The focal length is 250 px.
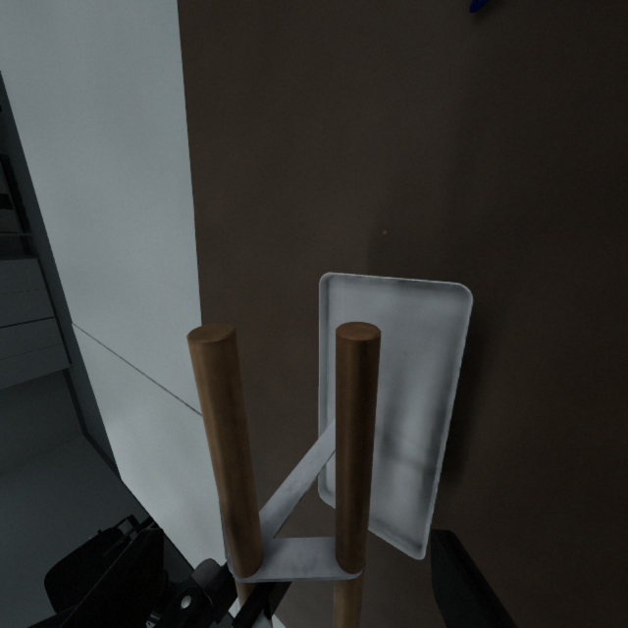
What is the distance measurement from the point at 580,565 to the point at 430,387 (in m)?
0.207

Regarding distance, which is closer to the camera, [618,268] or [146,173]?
[618,268]

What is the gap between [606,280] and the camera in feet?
0.522

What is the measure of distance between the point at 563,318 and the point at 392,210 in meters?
0.146

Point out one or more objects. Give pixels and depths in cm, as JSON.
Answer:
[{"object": "white stand", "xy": [400, 448], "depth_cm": 21.0}]

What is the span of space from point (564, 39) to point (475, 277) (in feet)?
0.457

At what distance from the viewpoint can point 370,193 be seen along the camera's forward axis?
22.4cm

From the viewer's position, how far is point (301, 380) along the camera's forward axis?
33.1cm

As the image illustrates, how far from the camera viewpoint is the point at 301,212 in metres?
0.266

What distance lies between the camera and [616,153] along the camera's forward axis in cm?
14.4

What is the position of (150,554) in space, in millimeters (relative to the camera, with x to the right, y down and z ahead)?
(-48, 72, 75)

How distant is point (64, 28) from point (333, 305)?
68.7 cm

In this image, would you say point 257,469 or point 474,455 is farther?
point 257,469

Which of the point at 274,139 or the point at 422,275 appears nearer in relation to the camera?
the point at 422,275

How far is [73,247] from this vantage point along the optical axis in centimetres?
68.3

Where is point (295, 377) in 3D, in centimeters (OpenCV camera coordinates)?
(-2.4, 8.4, 33.5)

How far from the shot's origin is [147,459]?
0.832 m

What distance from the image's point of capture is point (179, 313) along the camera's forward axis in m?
0.464
